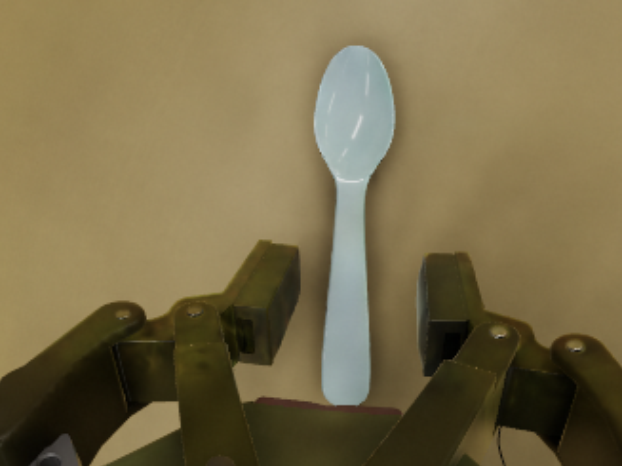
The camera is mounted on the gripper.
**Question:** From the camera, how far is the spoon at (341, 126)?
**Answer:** 20.6 centimetres

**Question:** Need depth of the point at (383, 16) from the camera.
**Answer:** 19.9 centimetres

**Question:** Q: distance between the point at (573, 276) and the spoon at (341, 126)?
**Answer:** 12.5 centimetres

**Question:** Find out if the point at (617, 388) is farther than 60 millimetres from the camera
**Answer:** yes

